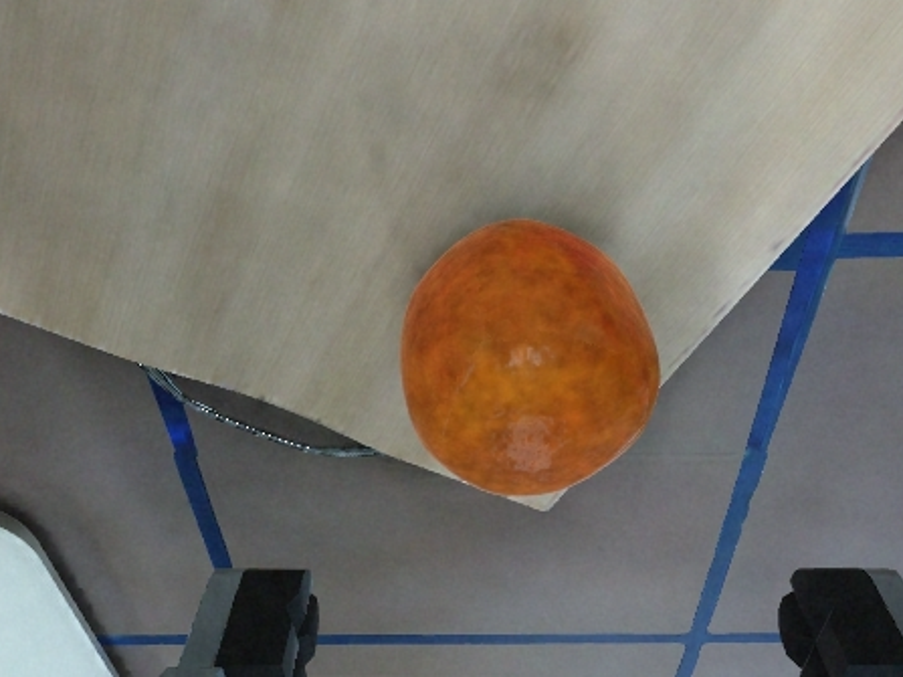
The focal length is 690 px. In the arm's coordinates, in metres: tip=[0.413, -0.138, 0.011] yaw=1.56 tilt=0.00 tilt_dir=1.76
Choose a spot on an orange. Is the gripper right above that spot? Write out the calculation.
Orange: at (562, 326)
Spot straight below the gripper: (528, 373)
Offset right in the picture ≈ 0.008 m
Offset up in the picture ≈ 0.008 m
Picture right, in the arm's axes = (cos(yaw), sin(yaw)) = (cos(1.56), sin(1.56)) = (0.011, 1.000)
Picture up, in the arm's axes = (-sin(yaw), cos(yaw)) = (-1.000, 0.011)
Move = offset right · picture right + offset up · picture up = 0.008 · (0.011, 1.000) + 0.008 · (-1.000, 0.011) = (-0.008, 0.008) m
New position = tip + move = (0.413, -0.138) + (-0.008, 0.008) = (0.405, -0.130) m
Length of the move = √((-0.008)² + 0.008²) = 0.011 m
Lined up (within 0.02 m)? 0.011 < 0.02, so yes
